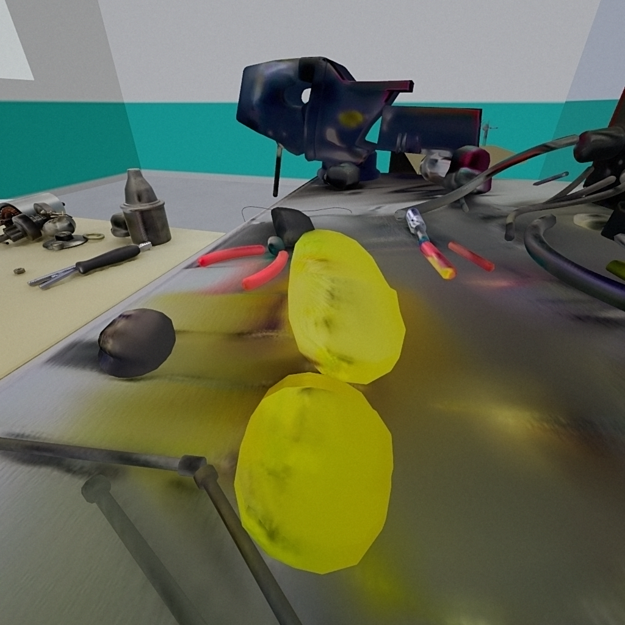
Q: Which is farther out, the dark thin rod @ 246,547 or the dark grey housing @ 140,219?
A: dark grey housing
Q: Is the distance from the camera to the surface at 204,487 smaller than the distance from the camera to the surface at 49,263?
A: yes
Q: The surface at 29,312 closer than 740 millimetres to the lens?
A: yes
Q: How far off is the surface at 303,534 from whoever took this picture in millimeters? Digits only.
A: 125
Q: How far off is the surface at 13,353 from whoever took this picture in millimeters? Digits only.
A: 342
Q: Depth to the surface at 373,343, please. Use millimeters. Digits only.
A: 214
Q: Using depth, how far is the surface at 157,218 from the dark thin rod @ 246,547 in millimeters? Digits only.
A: 578
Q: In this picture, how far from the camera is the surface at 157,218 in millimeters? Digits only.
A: 583
